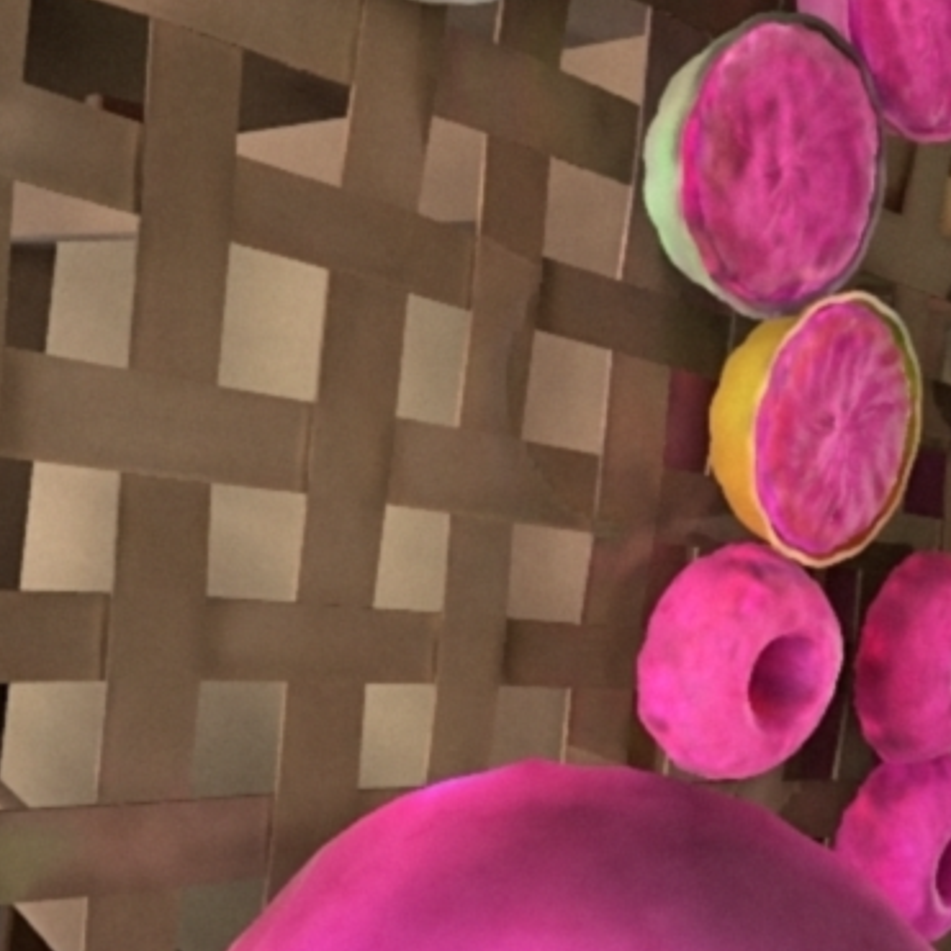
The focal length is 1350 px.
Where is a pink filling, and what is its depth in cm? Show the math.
Position in the image: (839, 355)
Edges: (807, 552), (853, 306)
Size in the image = √((853 − 807)² + (552 − 306)²) = 250 px
Real size ≈ 5.8 cm
Depth = focal length × real size / size in the image = 1350 × 5.8 / 250 = 31.3 cm
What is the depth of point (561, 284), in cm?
29.8
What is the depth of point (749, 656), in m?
0.30
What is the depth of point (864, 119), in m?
0.31
